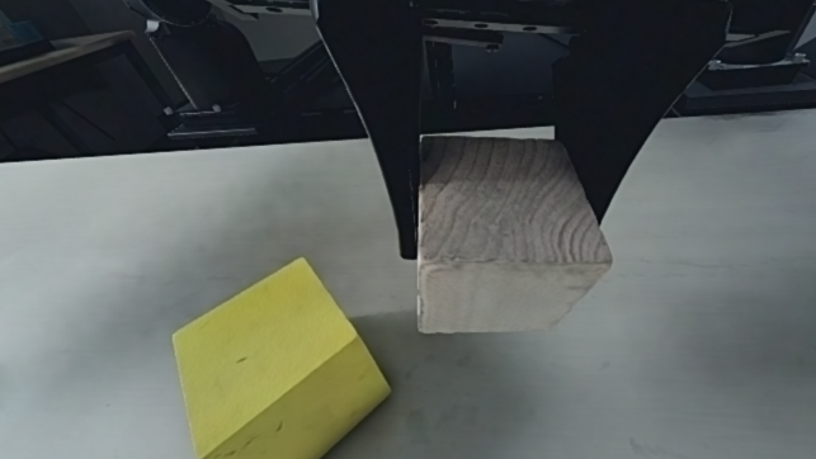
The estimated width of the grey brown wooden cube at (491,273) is 49 millimetres.
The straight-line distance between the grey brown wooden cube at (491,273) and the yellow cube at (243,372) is 107 millimetres.
